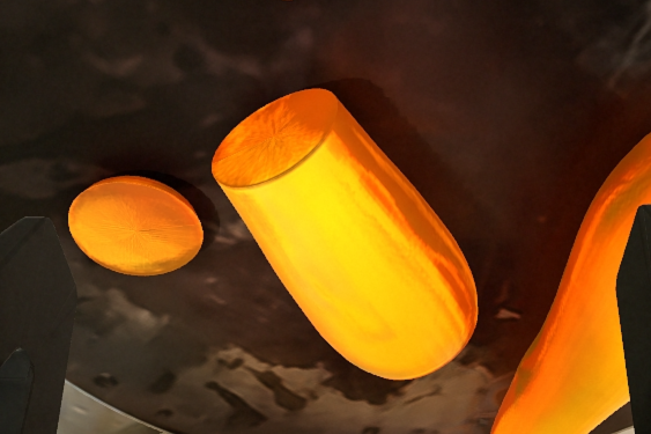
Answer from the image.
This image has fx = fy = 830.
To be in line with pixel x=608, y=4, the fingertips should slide 74 mm right.
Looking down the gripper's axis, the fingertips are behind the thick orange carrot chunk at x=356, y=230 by 102 mm.
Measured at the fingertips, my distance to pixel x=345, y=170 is 139 mm.
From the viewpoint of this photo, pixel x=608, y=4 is 245 mm away.
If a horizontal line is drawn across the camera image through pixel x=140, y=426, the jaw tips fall above it.
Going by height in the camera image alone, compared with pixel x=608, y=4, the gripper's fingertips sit lower.
